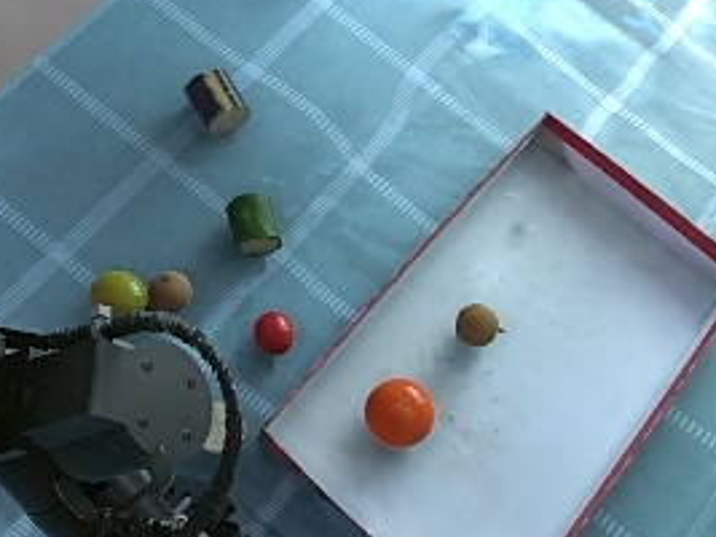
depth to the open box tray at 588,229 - 861mm
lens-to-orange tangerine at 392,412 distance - 738mm
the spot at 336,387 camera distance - 777mm
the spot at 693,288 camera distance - 856mm
